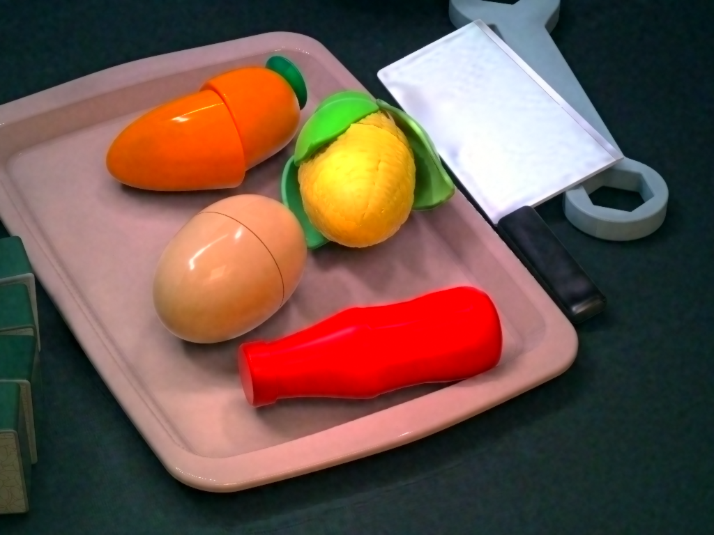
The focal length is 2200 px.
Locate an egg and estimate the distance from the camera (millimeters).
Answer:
(272, 224), 727 millimeters

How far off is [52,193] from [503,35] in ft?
0.63

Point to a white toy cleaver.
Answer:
[483,117]

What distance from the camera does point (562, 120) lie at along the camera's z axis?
32.12 inches

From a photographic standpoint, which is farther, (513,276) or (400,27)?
(400,27)

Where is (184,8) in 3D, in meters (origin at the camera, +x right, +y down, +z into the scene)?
(-0.070, -0.105, 0.895)

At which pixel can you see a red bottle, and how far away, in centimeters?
(332, 347), 70.1 centimeters

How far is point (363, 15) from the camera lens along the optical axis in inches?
35.21

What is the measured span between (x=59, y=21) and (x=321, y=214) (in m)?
0.19

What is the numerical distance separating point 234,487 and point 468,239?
0.15 meters

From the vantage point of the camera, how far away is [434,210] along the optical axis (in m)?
0.79

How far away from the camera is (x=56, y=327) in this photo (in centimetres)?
74.7

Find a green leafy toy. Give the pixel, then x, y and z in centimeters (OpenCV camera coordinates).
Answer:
[323,118], at (-1.2, -5.2, 76.8)

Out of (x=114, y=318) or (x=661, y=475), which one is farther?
(x=114, y=318)

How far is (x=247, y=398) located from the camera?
2.331 ft

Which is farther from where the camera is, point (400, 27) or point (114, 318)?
point (400, 27)

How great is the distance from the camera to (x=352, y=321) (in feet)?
2.31

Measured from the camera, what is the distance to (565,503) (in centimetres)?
69.2

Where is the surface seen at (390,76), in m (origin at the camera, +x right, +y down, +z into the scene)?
(0.013, -0.074, 0.856)

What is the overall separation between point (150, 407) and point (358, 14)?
0.821 ft

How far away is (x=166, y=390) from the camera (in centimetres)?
72.2
